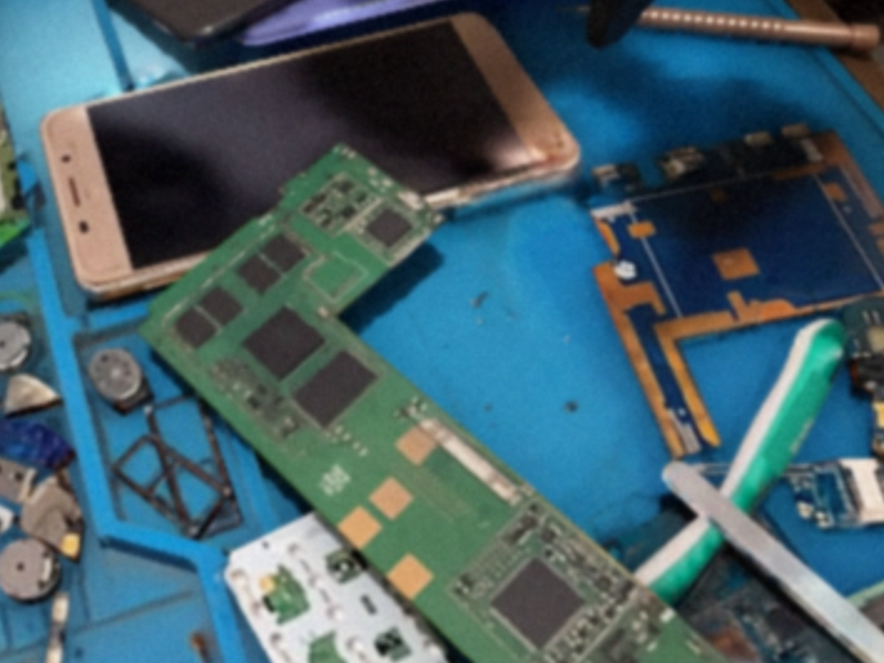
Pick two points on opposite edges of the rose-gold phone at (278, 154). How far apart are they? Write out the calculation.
Actual span ≈ 15.3 cm
Edge pixels: (57, 210), (538, 89)
Span in pixels = √((538 − 57)² + (210 − 89)²) = 496 px
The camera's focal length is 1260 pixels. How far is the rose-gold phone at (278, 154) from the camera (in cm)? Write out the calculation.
Distance = focal length × actual span / span in pixels = 1260 × 15.3 / 496 = 38.9 cm
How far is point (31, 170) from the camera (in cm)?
38.8
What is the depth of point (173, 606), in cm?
30.8
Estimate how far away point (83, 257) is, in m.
0.360
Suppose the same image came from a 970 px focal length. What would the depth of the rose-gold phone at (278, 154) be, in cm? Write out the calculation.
Distance = focal length × actual span / span in pixels = 970 × 15.3 / 496 = 29.9 cm
